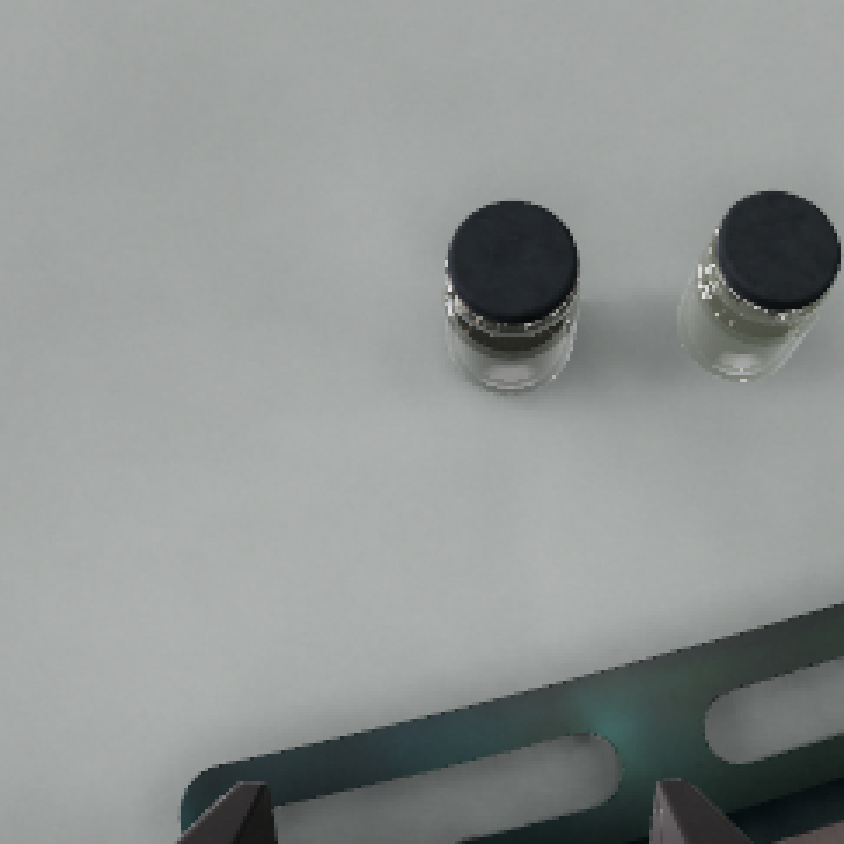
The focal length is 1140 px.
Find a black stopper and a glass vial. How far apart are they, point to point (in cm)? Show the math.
Black stopper: at (779, 237), depth ≈ 16.2 cm
Glass vial: at (494, 345), depth ≈ 17.1 cm
Gap in the image plane ≈ 4.5 cm
Depth gap = 17.1 − 16.2 = 0.9 cm
Distance = √(gap in the image plane² + depth gap²) = √(4.5² + 0.9²) = 4.6 cm
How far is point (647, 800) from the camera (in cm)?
16.8
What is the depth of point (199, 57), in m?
0.208
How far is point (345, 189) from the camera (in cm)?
20.1
